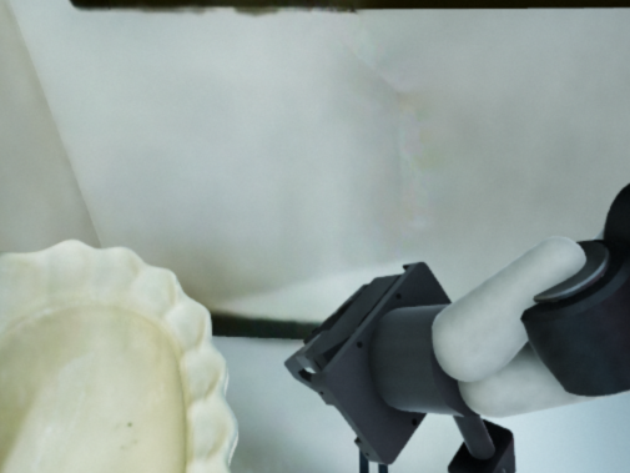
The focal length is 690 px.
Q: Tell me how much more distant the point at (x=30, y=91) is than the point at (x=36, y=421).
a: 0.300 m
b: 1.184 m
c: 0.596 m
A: a
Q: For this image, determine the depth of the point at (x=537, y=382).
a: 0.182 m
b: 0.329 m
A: b
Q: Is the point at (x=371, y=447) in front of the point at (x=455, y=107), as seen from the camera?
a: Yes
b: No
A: a
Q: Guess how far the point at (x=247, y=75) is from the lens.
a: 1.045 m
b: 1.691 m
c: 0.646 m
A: a
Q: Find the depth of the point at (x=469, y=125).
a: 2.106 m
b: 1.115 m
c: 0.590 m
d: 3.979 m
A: b
